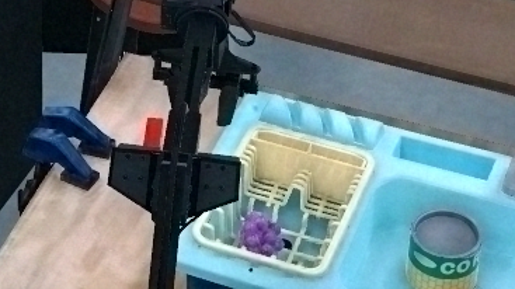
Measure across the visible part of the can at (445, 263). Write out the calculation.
Physical size ~ 6.4 cm
Endpoints: (407, 257), (478, 268)
Apparent size = sqrt((478 - 407)**2 + (268 - 257)**2) = 72 px
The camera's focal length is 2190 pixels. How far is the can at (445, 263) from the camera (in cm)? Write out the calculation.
Depth = focal length * physical size / apparent size = 2190 * 6.4 / 72 = 194.7 cm
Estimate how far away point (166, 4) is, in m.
1.928
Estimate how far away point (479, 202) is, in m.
2.040
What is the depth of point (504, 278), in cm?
203.2
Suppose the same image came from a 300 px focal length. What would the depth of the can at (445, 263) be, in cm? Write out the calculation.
Depth = focal length * physical size / apparent size = 300 * 6.4 / 72 = 26.7 cm
